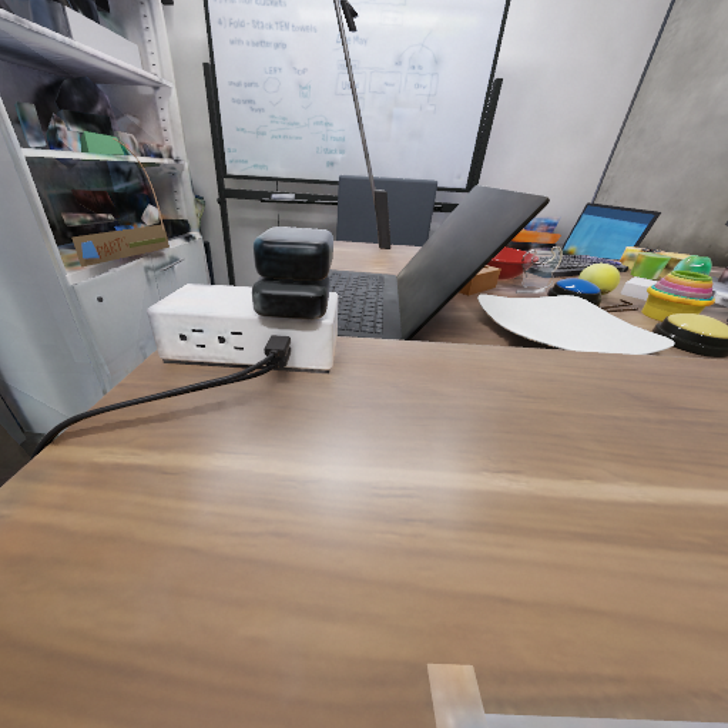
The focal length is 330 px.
the camera and the black power adapter seen at [307, 261] more than 0.1 m apart? Yes or no?

Yes

Verify: the black laptop seen at [430, 281] has smaller depth from the camera than the spot at pixel [426, 651]. Yes or no?

No

how much further is the spot at pixel [368, 371] than the black charging cable seen at [187, 389] from the cam
Round it. Answer in a sentence.

The spot at pixel [368, 371] is farther by 0.09 m.

I want to know how far the spot at pixel [187, 637] is from the camera. Round it. Answer in a sentence.

The spot at pixel [187, 637] sits about 0.11 m away.

